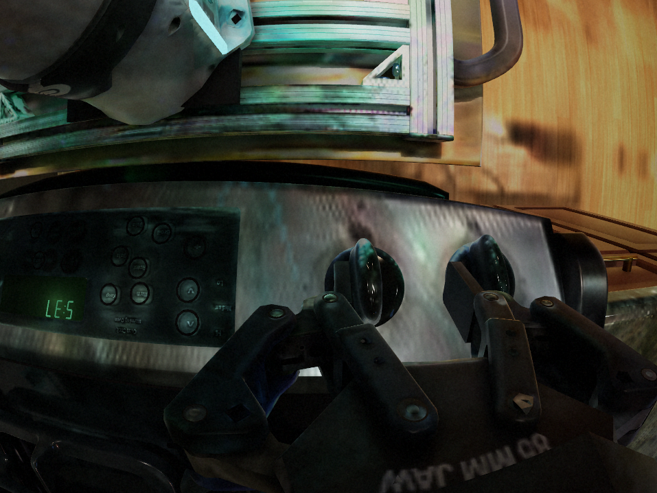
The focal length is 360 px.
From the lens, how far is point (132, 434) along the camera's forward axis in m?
0.213

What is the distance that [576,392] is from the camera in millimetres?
96

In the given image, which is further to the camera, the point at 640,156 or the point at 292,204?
the point at 640,156

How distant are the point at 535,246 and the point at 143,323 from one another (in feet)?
0.864

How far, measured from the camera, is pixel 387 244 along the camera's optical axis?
0.221m

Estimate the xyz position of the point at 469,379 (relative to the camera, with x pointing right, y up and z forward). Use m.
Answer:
(0.037, -0.035, 0.087)

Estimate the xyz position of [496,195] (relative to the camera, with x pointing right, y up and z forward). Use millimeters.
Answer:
(545, 166, 1086)

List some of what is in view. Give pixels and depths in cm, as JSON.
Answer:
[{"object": "gas stove grate", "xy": [163, 480], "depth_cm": 19.1}]

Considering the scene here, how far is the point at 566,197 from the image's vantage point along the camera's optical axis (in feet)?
3.563

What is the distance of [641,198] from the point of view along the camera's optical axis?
108.2 centimetres

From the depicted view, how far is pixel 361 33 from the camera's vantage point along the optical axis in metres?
0.254

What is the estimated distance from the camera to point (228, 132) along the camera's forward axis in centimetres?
27.4

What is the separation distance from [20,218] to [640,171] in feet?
5.740

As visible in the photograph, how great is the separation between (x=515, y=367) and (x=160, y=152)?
13.15 inches

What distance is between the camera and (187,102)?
0.848 feet

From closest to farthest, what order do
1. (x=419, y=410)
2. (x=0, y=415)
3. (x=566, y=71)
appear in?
(x=419, y=410) → (x=0, y=415) → (x=566, y=71)

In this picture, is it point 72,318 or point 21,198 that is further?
point 21,198

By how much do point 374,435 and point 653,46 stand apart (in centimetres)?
186.2
